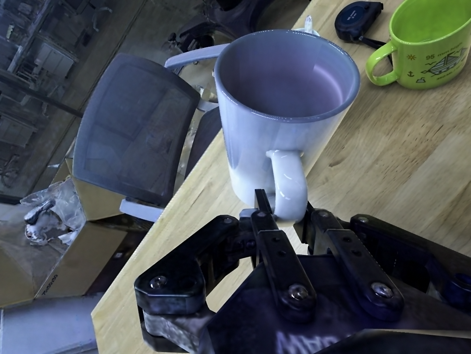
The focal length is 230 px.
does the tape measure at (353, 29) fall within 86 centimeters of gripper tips Yep
